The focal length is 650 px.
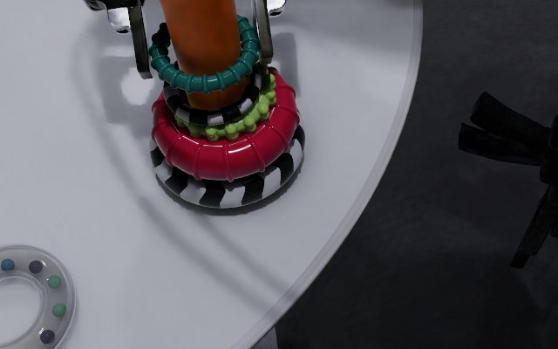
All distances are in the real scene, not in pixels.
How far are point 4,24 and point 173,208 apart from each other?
0.234 meters

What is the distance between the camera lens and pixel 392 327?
1.489 metres

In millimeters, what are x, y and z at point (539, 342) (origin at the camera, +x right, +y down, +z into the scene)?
(581, 375, 1461)

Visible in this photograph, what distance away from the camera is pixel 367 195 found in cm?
43.5

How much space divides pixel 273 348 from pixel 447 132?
0.766 m

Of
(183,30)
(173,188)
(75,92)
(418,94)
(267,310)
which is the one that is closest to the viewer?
(183,30)

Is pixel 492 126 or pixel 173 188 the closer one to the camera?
pixel 173 188

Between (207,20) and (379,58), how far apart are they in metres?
0.205

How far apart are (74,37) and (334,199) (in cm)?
25.4

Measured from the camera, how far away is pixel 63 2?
54.8 centimetres

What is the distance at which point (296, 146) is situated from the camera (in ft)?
1.405

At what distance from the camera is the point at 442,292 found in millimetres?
1532

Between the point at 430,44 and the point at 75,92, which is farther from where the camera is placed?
the point at 430,44

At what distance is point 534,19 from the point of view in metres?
2.016

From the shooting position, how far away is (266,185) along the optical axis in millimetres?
416

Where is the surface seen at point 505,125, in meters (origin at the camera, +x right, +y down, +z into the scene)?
(0.187, -0.041, 0.541)

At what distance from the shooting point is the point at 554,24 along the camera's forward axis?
2.001m
